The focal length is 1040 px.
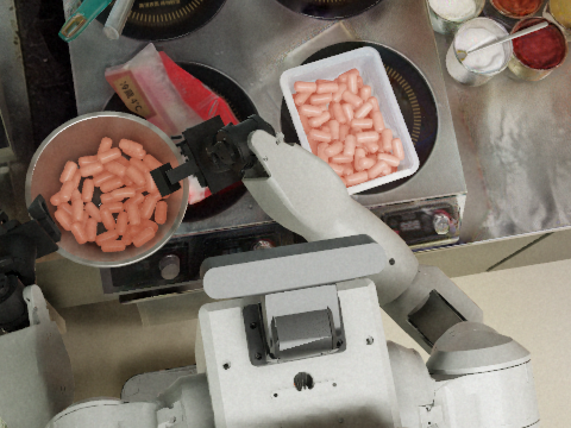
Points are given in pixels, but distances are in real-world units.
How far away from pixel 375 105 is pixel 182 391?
2.834 feet

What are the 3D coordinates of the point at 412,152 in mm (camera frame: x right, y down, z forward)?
(218, -106, 1791)

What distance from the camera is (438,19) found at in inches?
80.12

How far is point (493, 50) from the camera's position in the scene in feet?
6.727

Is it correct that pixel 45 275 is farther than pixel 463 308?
Yes

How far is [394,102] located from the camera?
1808 mm

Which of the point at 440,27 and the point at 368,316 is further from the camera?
the point at 440,27

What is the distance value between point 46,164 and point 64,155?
0.139 feet

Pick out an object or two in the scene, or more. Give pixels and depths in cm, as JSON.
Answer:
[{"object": "white plastic tray", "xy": [368, 68], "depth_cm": 185.1}]

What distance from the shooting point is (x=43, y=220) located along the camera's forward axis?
1576 millimetres

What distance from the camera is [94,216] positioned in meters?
1.768

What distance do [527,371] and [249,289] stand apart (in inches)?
14.26

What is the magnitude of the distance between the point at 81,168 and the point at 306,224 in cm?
50.2

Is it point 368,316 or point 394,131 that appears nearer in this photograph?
point 368,316

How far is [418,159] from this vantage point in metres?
1.789

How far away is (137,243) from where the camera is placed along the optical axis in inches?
68.72

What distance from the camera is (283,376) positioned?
104.4 cm

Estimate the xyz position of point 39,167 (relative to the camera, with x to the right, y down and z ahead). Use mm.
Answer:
(-401, -77, 1712)
